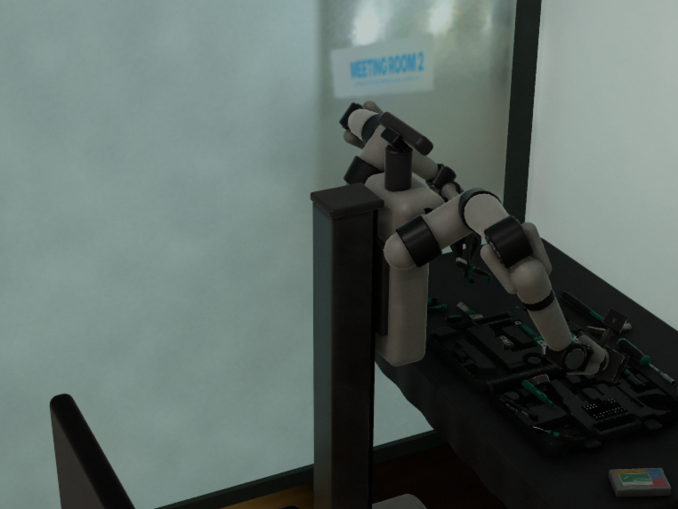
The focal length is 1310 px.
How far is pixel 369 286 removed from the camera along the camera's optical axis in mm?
2879

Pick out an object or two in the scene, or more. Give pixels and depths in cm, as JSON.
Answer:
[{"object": "black chair", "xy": [95, 489], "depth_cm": 238.7}, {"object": "large green black screwdriver", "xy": [643, 360], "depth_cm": 312.2}]

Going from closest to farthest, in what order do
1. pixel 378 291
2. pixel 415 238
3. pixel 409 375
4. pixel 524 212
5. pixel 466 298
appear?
pixel 415 238
pixel 378 291
pixel 409 375
pixel 466 298
pixel 524 212

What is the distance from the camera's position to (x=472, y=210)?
8.678 feet

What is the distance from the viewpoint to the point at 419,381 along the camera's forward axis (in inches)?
123.07

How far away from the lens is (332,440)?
3016 millimetres

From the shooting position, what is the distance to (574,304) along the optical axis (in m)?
3.377

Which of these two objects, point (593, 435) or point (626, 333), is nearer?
point (593, 435)

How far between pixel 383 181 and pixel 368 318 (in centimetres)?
30.4

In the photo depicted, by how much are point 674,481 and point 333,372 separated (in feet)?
2.523

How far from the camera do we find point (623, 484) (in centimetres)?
268.1

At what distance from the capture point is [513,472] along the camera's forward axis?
2.768 metres

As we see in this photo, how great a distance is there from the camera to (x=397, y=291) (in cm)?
288.0

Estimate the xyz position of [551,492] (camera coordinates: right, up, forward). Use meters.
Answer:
(0.435, -0.488, 2.689)

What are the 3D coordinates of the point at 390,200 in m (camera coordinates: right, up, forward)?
(0.110, 0.116, 2.828)

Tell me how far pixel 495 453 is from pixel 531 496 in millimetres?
150

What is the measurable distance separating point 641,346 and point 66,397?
141.3cm

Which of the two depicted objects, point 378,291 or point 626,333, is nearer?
point 378,291
